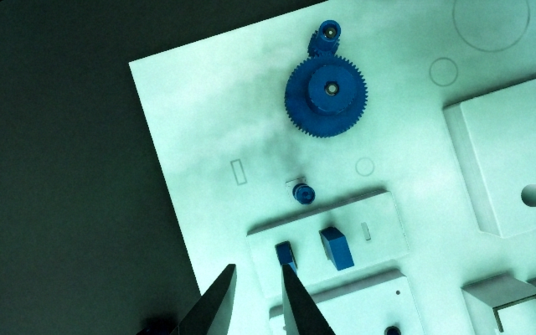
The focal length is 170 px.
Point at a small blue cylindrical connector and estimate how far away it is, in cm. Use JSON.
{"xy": [303, 197], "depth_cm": 11.1}
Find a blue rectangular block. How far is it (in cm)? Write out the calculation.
Pixel: (331, 243)
Edge pixels: (327, 252), (348, 245)
Apparent size = √((348 - 327)² + (252 - 245)²) = 22 px
True size ≈ 1.5 cm
Depth = focal length × true size / apparent size = 170 × 1.5 / 22 = 11.6 cm
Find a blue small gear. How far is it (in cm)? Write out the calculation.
Pixel: (329, 45)
Edge pixels: (310, 38), (338, 38)
Apparent size = 338 - 310 = 28 px
True size ≈ 2.1 cm
Depth = focal length × true size / apparent size = 170 × 2.1 / 28 = 12.8 cm
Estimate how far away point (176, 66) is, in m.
0.136
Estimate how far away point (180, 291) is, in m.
0.143
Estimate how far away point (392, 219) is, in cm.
12.8
